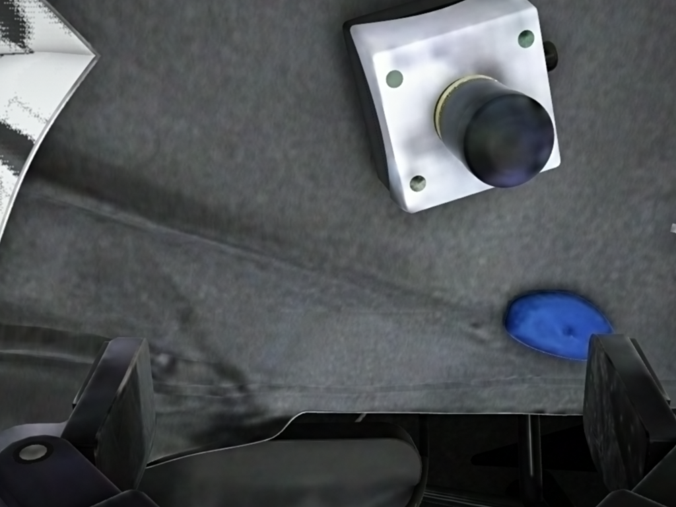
**Question:** Can you tell how far pixel (383, 185) is from the camera? (in inches) Round it.
**Answer:** I'd say 19 in.

**Question:** Note to self: check how much farther pixel (661, 154) is from the camera than the emergency stop box at (483, 70). (in inches) Round it.
**Answer:** It's 4 in farther away.

**Question:** Depth to pixel (405, 456), please. (in inches) Round it.
**Answer:** 21 in, roughly.

